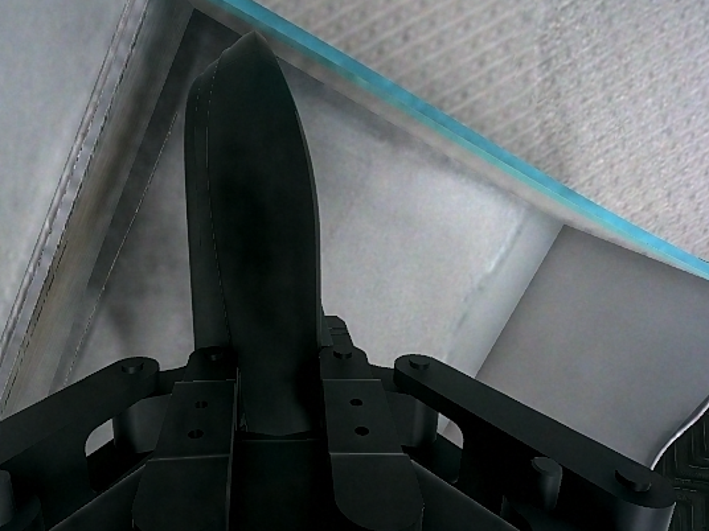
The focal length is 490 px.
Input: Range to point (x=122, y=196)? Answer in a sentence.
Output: Measured from the camera, point (x=122, y=196) is 191 millimetres away.
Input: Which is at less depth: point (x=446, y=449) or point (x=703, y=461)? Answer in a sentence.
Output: Of point (x=446, y=449) and point (x=703, y=461), the one in front from the camera's view is point (x=446, y=449).
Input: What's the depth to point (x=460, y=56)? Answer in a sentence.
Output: Point (x=460, y=56) is at a depth of 217 millimetres.
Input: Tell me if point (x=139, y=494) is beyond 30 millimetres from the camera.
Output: yes
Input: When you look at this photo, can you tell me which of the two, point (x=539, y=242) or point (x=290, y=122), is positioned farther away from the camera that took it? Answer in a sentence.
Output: Looking at point (x=539, y=242) and point (x=290, y=122), the one further back is point (x=539, y=242).
